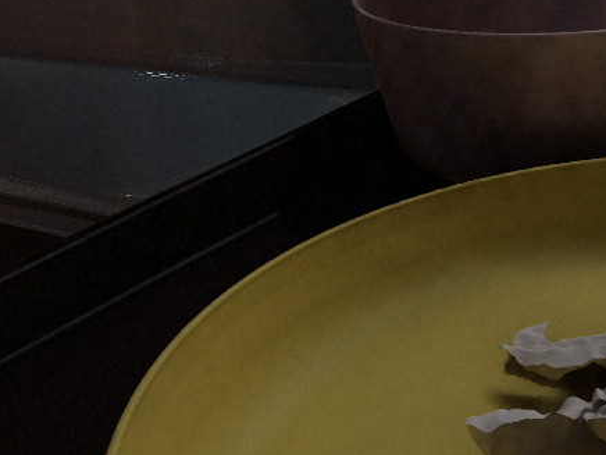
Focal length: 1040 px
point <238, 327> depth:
0.193m.
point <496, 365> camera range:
0.195m.
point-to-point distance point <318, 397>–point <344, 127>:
0.133m.
